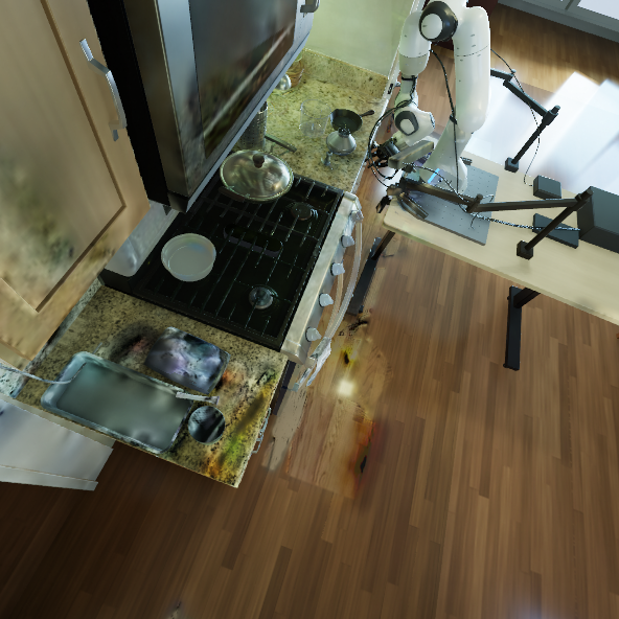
**Compute the norm of the vector from the stove grate @ (220,321) to the microwave door @ (209,31). Report lengths in m. Return JSON.**
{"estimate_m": 0.75}

**How far are the mottled rounded rectangle @ (206,370) and the small cylindrical container @ (201,430) from each other, in m? Return JSON.**
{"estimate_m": 0.20}

**In three-dimensional space, how far apart are pixel (61,385) and the baking tray @ (128,411), in m? Return JSON.**
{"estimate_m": 0.19}

**how far is pixel (504,360) from pixel (461,551) in real life
Report lengths in m. Return JSON.**
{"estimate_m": 1.14}

**Can you tell how far the mottled rounded rectangle @ (206,370) is from the camera, in m? Return JSON.**
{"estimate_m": 1.05}

**Determine the distance from pixel (412,411) to pixel (549,428). Report lengths in m. Return JSON.**
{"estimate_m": 0.84}

**What's the depth to the baking tray @ (128,411), in m? Return JSON.**
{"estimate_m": 0.98}

